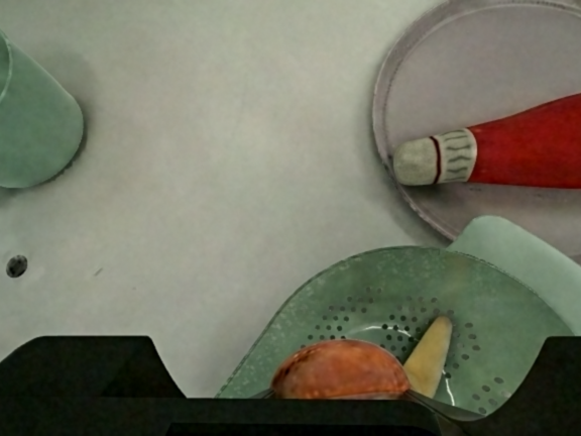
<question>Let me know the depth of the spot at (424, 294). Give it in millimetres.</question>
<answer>roughly 229 mm</answer>
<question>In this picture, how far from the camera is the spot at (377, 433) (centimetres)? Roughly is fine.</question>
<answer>roughly 3 cm</answer>
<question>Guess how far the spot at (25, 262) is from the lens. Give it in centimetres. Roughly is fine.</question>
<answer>roughly 32 cm</answer>
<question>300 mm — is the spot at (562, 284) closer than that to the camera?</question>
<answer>yes</answer>
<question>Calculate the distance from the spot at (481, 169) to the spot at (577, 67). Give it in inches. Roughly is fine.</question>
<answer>roughly 6 in</answer>
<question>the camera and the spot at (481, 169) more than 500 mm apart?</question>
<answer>no</answer>
